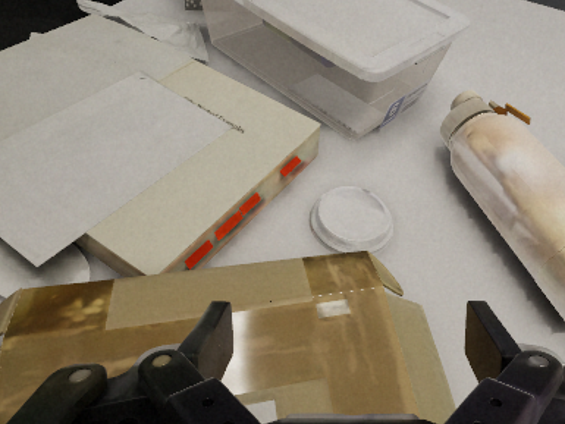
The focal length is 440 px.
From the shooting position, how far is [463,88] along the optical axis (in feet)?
2.048

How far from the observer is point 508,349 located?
12.2 centimetres

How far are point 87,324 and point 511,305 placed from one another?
351 mm

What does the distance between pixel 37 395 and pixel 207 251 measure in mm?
285

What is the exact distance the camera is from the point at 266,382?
0.295 meters

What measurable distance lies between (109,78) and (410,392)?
0.444m

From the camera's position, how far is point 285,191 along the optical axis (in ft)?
1.566

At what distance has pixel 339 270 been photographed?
1.142 ft

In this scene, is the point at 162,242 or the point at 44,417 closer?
the point at 44,417

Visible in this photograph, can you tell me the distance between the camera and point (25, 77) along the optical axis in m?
0.512

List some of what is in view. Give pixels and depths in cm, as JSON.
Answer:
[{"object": "white paper sheet", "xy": [88, 173], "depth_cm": 42.4}, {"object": "cream flask", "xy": [518, 175], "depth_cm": 39.5}, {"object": "cream textbook", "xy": [160, 229], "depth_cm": 38.9}, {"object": "white round lid", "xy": [352, 209], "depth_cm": 44.3}]

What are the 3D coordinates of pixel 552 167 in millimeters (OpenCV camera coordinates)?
(258, -42, 389)

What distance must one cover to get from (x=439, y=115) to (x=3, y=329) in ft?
1.695

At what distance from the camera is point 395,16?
0.514m

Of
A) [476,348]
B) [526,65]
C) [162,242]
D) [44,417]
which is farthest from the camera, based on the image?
[526,65]

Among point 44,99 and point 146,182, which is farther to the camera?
point 44,99

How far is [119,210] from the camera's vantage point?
1.314 feet

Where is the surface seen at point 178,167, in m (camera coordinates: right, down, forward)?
(-0.096, -0.043, 0.434)
